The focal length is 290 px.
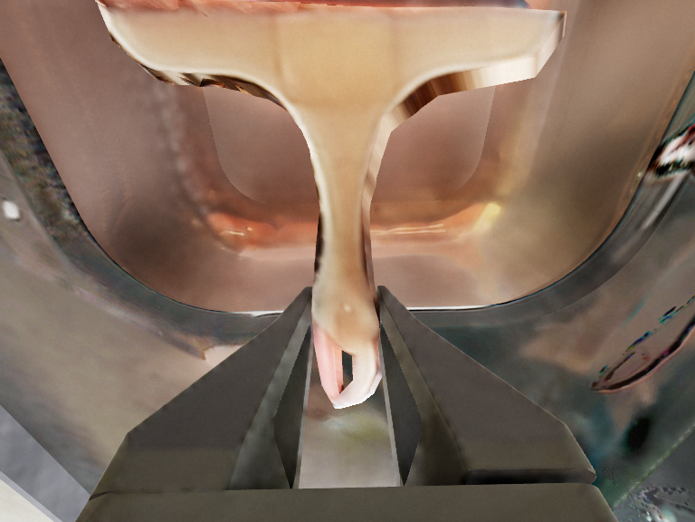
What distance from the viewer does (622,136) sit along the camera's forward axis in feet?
0.53

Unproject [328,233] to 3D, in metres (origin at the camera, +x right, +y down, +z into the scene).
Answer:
(-0.006, -0.009, 0.092)

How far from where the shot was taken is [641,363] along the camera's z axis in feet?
0.62

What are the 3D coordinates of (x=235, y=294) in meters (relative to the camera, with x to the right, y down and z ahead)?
(-0.081, 0.024, 0.206)

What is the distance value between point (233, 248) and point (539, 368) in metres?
0.25

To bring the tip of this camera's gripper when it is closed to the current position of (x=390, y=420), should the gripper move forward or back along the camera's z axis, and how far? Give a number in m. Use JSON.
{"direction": "back", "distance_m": 0.025}

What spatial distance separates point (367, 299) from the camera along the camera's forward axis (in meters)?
0.10

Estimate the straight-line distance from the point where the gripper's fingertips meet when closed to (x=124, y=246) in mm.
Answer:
152

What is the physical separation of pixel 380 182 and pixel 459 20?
0.18m

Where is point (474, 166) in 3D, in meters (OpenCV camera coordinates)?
(0.112, -0.083, 0.252)

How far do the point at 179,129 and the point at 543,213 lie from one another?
288 millimetres

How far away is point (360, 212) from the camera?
0.291ft

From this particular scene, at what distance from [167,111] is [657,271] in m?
0.33

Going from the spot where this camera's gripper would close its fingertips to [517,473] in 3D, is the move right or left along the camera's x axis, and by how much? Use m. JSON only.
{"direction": "right", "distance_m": 0.025}

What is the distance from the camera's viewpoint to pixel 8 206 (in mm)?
128

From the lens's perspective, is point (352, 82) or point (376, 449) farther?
point (376, 449)

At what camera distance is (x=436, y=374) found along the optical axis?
5.8 cm

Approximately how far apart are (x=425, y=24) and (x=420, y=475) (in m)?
0.11

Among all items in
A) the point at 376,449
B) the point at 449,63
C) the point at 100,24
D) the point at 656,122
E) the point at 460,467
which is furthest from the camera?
the point at 376,449

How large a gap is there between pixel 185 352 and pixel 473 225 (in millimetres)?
248

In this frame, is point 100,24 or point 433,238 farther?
point 433,238

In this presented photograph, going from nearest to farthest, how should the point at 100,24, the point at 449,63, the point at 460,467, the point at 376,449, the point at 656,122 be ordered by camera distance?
the point at 460,467 → the point at 449,63 → the point at 656,122 → the point at 100,24 → the point at 376,449

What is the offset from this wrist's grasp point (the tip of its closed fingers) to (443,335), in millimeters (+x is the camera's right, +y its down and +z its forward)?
(59, 30, 55)

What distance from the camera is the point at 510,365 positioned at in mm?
187

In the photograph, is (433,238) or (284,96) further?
(433,238)

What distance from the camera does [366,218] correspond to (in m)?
0.09

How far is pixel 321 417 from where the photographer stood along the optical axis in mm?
211
